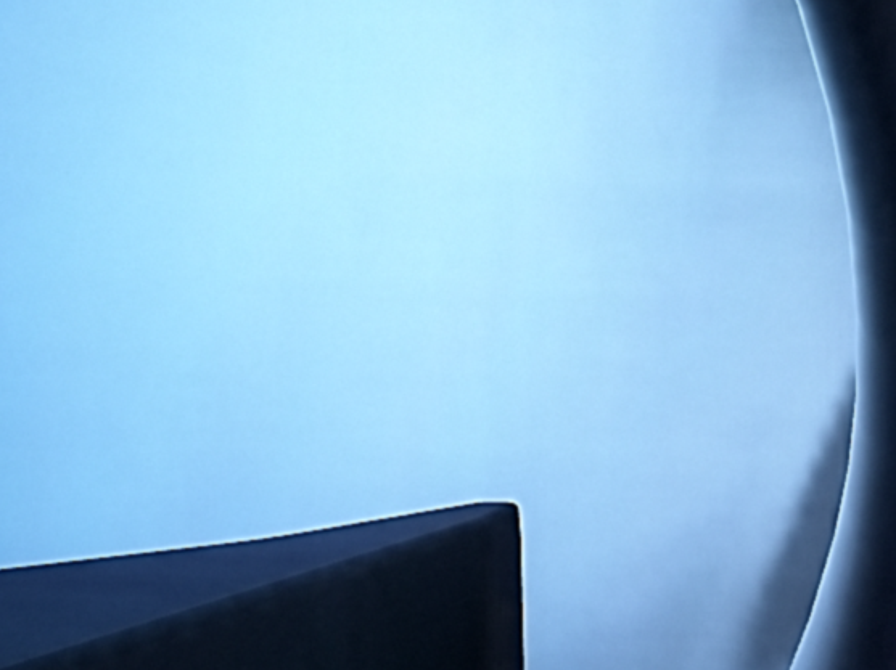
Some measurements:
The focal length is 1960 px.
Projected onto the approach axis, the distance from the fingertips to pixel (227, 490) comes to 0.054 m.
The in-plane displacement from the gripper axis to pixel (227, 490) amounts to 0.052 m left and 0.017 m down.
